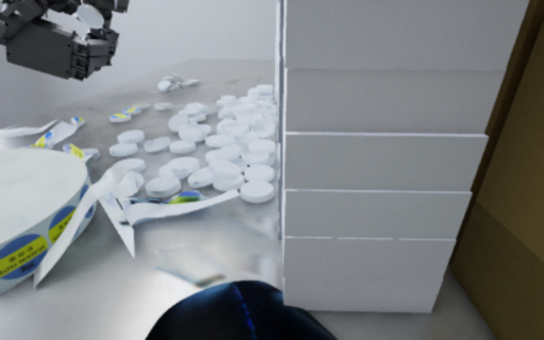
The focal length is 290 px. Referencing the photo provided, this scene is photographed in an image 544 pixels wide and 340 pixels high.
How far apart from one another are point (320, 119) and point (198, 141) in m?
0.499

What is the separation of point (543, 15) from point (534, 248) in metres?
0.168

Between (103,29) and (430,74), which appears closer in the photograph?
(430,74)

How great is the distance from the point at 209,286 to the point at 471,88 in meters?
0.275

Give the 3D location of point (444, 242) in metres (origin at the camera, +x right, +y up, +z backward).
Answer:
(0.136, -0.057, -0.229)

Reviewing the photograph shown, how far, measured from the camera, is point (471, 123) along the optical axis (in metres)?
0.194

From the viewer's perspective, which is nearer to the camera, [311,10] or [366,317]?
[311,10]

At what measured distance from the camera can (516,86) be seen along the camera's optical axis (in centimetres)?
23.3

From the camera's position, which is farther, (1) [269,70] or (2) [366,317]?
(1) [269,70]

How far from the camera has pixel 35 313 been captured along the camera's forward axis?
26.4 centimetres

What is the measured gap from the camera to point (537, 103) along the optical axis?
20.9 cm

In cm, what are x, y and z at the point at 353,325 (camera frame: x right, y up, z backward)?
(7.1, -13.7, -25.5)

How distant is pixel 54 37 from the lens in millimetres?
549

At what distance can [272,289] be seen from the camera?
0.284m

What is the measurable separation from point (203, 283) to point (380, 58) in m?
0.257

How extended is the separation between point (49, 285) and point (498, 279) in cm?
41.7

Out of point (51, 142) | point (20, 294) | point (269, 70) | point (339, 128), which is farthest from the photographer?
point (269, 70)

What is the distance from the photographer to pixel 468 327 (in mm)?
254

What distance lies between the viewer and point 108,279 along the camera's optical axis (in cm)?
29.9

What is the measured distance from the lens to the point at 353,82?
18.4 cm

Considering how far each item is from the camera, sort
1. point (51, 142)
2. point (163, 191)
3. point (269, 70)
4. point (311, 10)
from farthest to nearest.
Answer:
point (269, 70)
point (51, 142)
point (163, 191)
point (311, 10)

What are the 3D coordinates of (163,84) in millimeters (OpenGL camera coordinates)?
(-430, 337, -1147)

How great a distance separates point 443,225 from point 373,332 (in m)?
0.110
